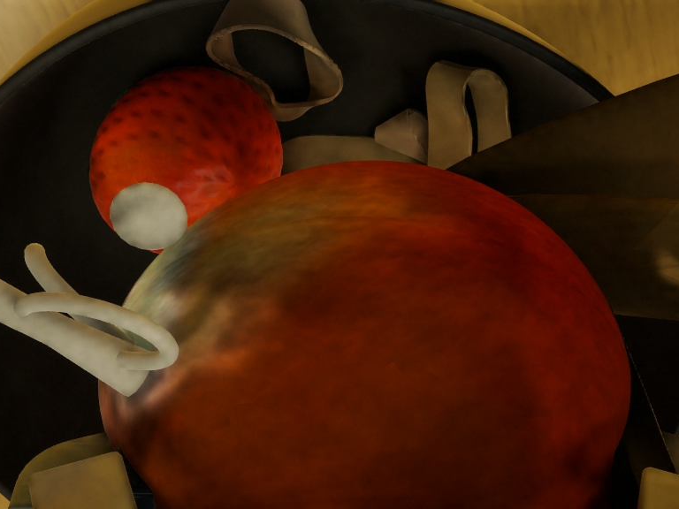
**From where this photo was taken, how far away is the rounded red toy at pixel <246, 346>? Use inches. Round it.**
4 inches

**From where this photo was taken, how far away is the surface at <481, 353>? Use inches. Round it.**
4 inches

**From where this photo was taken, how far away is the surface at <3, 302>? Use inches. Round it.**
4 inches

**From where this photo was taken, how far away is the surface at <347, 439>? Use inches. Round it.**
4 inches

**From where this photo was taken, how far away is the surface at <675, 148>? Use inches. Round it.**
6 inches

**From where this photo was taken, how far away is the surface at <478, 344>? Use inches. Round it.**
4 inches

